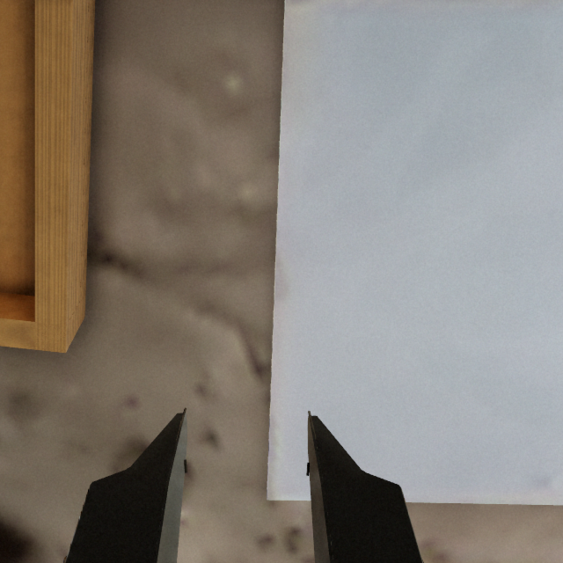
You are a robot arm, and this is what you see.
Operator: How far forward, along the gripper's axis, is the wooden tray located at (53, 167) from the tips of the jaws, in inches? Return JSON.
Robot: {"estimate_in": 1.6}
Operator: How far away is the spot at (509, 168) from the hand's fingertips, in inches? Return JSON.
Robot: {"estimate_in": 4.0}
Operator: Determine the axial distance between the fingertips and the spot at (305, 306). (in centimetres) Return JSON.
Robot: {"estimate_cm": 6.3}
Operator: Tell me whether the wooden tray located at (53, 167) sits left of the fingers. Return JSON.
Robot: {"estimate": true}
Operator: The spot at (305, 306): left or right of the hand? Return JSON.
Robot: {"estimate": "right"}
